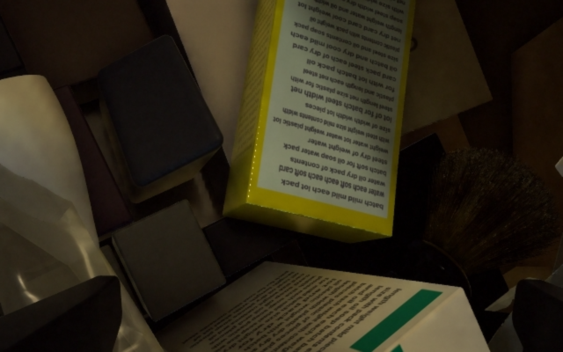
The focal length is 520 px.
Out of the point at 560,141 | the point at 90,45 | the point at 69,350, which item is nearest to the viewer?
the point at 69,350

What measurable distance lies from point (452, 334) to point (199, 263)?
6.9 centimetres

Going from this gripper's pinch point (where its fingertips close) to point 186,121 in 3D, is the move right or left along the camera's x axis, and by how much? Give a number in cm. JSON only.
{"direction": "left", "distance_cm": 3.4}

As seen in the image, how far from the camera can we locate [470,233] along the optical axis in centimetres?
17.0

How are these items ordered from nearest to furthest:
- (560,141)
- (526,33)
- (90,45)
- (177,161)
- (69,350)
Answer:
(69,350) → (177,161) → (90,45) → (560,141) → (526,33)

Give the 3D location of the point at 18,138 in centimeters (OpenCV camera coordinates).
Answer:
(-5.9, -0.8, 11.7)

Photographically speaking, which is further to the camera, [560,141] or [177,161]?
[560,141]

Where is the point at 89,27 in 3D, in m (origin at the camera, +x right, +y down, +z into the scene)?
(-0.062, -0.047, 0.166)

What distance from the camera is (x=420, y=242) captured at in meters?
0.170

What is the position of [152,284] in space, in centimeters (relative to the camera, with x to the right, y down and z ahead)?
(-3.4, 2.9, 13.6)

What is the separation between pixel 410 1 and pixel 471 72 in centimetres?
5.2

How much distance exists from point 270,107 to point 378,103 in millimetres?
34

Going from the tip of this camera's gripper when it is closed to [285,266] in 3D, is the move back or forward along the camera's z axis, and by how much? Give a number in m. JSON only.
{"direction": "forward", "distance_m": 0.057}

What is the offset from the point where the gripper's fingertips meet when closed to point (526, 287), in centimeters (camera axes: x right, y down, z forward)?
(4.1, -0.4, -0.6)

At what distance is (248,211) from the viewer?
14.4 cm

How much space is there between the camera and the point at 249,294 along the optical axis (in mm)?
157

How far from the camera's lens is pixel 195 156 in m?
0.139

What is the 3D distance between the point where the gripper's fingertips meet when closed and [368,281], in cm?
2.2

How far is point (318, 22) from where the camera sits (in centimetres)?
15.0

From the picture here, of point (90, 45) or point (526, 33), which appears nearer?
point (90, 45)

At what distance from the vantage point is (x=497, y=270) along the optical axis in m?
0.206

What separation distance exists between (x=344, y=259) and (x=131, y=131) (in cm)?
8.5

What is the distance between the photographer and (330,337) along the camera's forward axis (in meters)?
0.108

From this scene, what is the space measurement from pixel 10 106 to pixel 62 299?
5.1cm

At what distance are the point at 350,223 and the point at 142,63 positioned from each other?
7.5 cm

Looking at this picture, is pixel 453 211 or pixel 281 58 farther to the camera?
pixel 453 211

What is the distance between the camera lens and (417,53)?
0.193 meters
